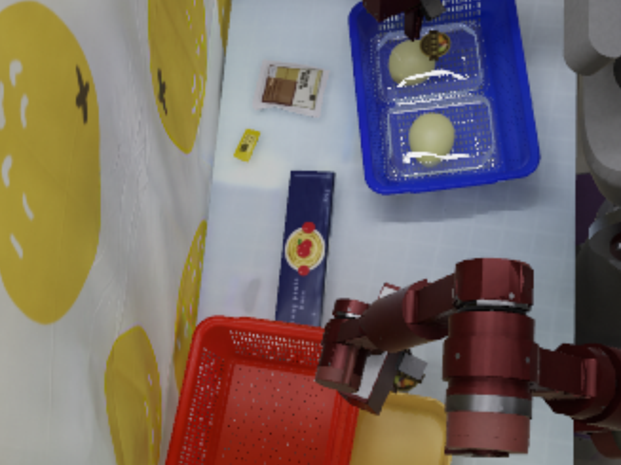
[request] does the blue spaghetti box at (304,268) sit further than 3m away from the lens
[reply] nope
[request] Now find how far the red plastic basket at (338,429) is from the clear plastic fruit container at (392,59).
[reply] Looks like 0.61m.
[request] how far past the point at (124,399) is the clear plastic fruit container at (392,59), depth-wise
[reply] That's about 0.42m.
